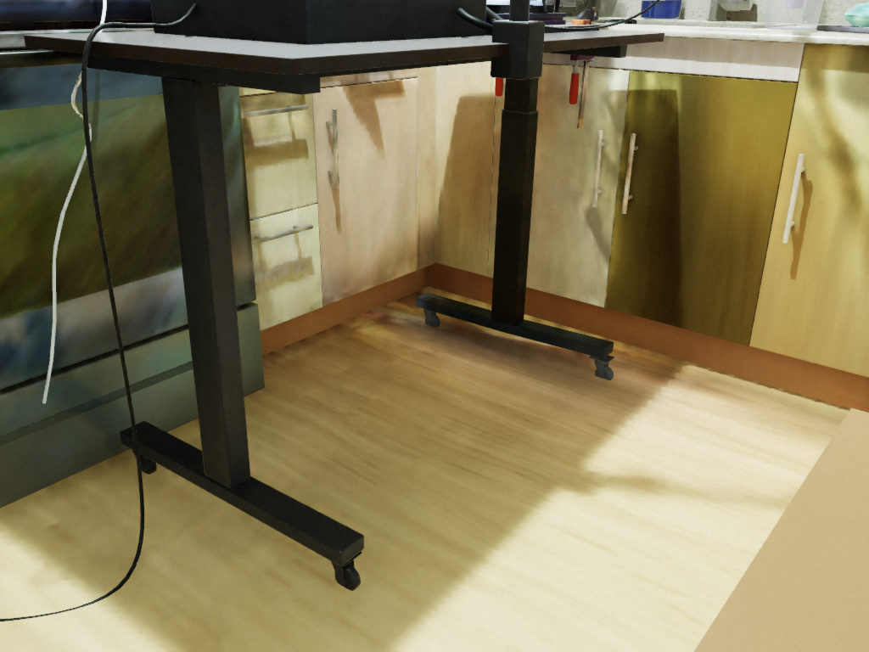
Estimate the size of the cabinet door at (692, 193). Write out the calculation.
Physical size ~ 63.3 cm
Opposite edges: (668, 324), (714, 76)
Apparent size = sqrt((714 - 668)**2 + (324 - 76)**2) = 252 px
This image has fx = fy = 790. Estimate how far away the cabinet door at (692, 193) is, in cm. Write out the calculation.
Distance = focal length * physical size / apparent size = 790 * 63.3 / 252 = 198.4 cm
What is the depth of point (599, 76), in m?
2.03
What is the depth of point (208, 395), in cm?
138.5
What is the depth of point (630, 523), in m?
1.51
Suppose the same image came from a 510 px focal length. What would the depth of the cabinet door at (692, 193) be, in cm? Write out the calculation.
Distance = focal length * physical size / apparent size = 510 * 63.3 / 252 = 128.1 cm
